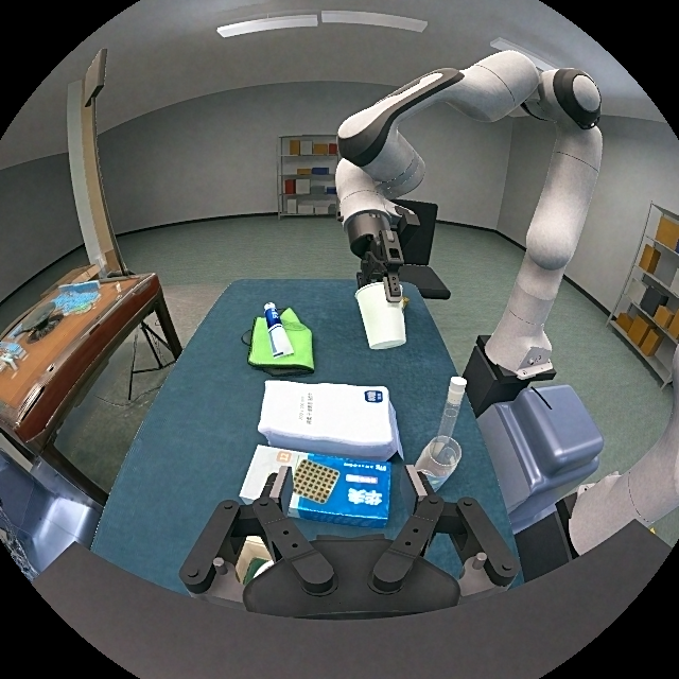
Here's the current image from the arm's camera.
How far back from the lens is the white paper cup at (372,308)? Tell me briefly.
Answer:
15.0 in or so.
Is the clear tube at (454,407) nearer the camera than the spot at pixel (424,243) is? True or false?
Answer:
true
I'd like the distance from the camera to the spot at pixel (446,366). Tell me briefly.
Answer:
Somewhere near 25.2 in.
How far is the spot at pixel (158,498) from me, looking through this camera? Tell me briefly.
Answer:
Estimated at 13.3 in.
